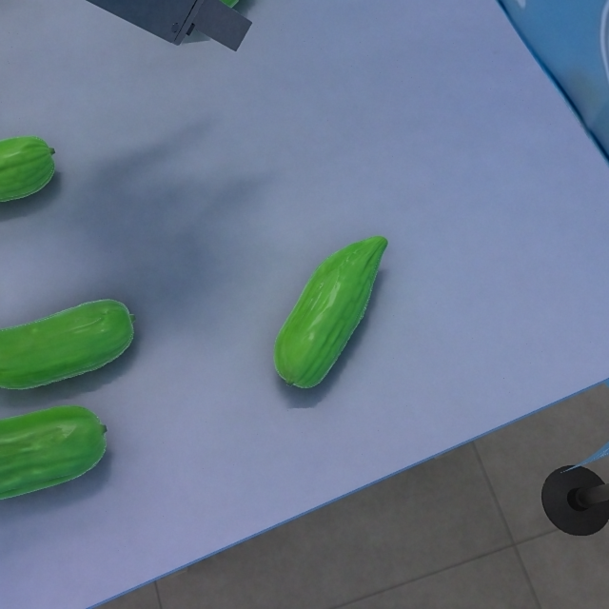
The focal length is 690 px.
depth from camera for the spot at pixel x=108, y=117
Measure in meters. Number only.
0.609
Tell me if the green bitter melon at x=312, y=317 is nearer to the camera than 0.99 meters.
Yep
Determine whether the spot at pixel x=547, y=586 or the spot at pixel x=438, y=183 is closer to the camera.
spot at pixel x=438, y=183
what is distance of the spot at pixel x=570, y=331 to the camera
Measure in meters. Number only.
0.539
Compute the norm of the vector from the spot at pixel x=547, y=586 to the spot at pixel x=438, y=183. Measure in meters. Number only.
0.865
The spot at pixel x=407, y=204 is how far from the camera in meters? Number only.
0.579
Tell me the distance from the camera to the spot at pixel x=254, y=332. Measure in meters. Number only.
0.536
